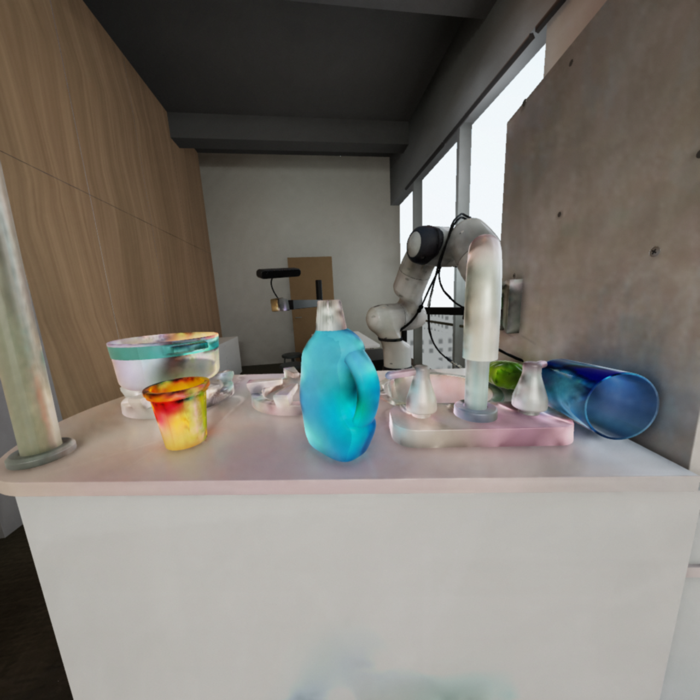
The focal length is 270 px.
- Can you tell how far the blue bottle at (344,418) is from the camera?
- 7.9 inches
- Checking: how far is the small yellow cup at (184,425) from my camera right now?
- 9.3 inches
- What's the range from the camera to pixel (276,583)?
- 8.3 inches
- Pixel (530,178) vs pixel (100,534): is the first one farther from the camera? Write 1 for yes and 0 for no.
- 1
